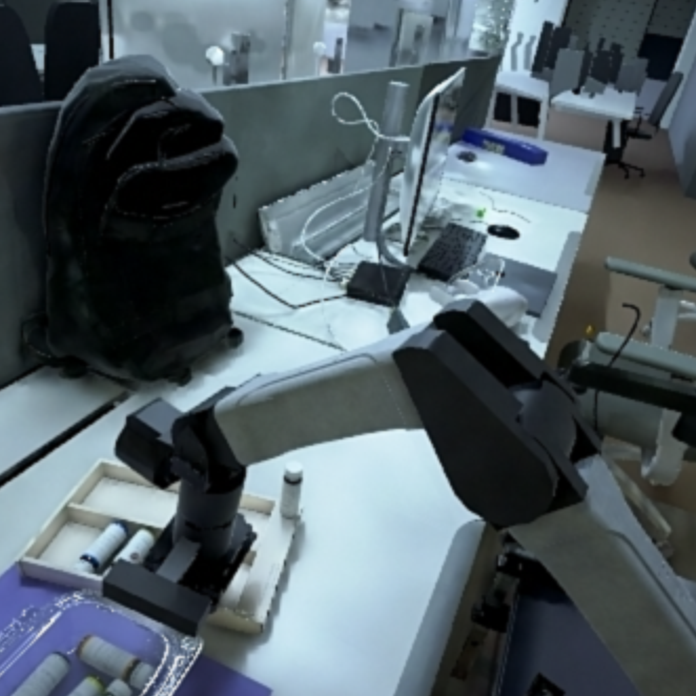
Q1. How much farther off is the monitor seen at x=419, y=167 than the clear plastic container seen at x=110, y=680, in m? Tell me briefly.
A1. My estimate is 0.854 metres.

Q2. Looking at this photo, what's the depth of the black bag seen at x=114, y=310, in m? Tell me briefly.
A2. That's 0.945 metres.

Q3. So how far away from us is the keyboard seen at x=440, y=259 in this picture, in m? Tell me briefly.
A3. Depth: 1.672 metres.

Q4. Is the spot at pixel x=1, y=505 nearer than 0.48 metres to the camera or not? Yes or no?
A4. No

